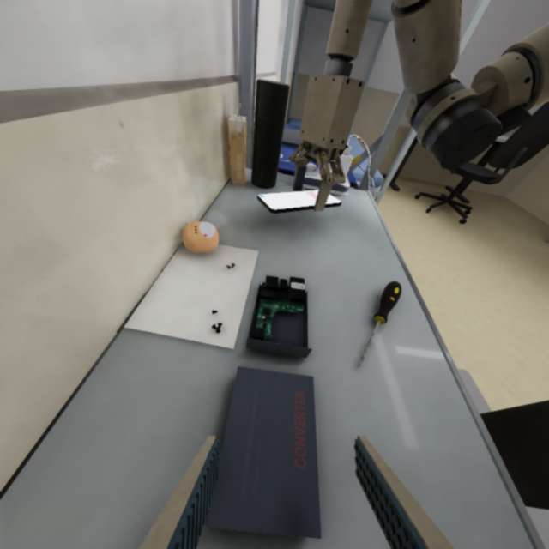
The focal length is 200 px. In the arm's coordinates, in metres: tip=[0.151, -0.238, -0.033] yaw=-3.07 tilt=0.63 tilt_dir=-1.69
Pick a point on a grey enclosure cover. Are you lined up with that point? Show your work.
Grey enclosure cover: pixel (250, 465)
Going straight down, the gripper lands at: (276, 446)
Gap right in the image ≈ -0.019 m
Gap up in the image ≈ -0.011 m
Image right, in the arm's axes = (cos(yaw), sin(yaw)) = (cos(-3.07), sin(-3.07)) = (-0.997, -0.072)
Image up, in the arm's axes = (-sin(yaw), cos(yaw)) = (0.072, -0.997)
Move = gap right × image right + gap up × image up = -0.019 × (-0.997, -0.072) + (-0.011) × (0.072, -0.997) = (0.018, 0.012) m
New position = tip + move = (0.151, -0.238) + (0.018, 0.012) = (0.169, -0.226) m
Distance to move = √(0.018² + 0.012²) = 0.022 m
Lined up (within 0.02 m)? 0.022 ≥ 0.02, so no
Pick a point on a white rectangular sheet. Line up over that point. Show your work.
White rectangular sheet: pixel (175, 312)
Going straight down, the gripper lands at: (276, 446)
Gap right in the image ≈ -0.119 m
Gap up in the image ≈ 0.123 m
Image right, in the arm's axes = (cos(yaw), sin(yaw)) = (cos(-3.07), sin(-3.07)) = (-0.997, -0.072)
Image up, in the arm's axes = (-sin(yaw), cos(yaw)) = (0.072, -0.997)
Move = gap right × image right + gap up × image up = -0.119 × (-0.997, -0.072) + 0.123 × (0.072, -0.997) = (0.127, -0.114) m
New position = tip + move = (0.151, -0.238) + (0.127, -0.114) = (0.278, -0.352) m
Distance to move = √(0.127² + (-0.114)²) = 0.171 m
Lined up before moving (within 0.02 m)? 0.171 ≥ 0.02, so no
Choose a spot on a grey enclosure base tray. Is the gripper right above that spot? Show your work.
Grey enclosure base tray: pixel (282, 339)
Going straight down, the gripper lands at: (276, 446)
Gap right in the image ≈ 0.012 m
Gap up in the image ≈ 0.097 m
Image right, in the arm's axes = (cos(yaw), sin(yaw)) = (cos(-3.07), sin(-3.07)) = (-0.997, -0.072)
Image up, in the arm's axes = (-sin(yaw), cos(yaw)) = (0.072, -0.997)
Move = gap right × image right + gap up × image up = 0.012 × (-0.997, -0.072) + 0.097 × (0.072, -0.997) = (-0.005, -0.098) m
New position = tip + move = (0.151, -0.238) + (-0.005, -0.098) = (0.146, -0.336) m
Distance to move = √((-0.005)² + (-0.098)²) = 0.098 m
Lined up (within 0.02 m)? 0.098 ≥ 0.02, so no
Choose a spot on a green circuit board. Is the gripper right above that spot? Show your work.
Green circuit board: pixel (292, 294)
Going straight down, the gripper lands at: (276, 446)
Gap right in the image ≈ 0.024 m
Gap up in the image ≈ 0.156 m
Image right, in the arm's axes = (cos(yaw), sin(yaw)) = (cos(-3.07), sin(-3.07)) = (-0.997, -0.072)
Image up, in the arm's axes = (-sin(yaw), cos(yaw)) = (0.072, -0.997)
Move = gap right × image right + gap up × image up = 0.024 × (-0.997, -0.072) + 0.156 × (0.072, -0.997) = (-0.013, -0.157) m
New position = tip + move = (0.151, -0.238) + (-0.013, -0.157) = (0.138, -0.395) m
Distance to move = √((-0.013)² + (-0.157)²) = 0.158 m
Lined up (within 0.02 m)? 0.158 ≥ 0.02, so no
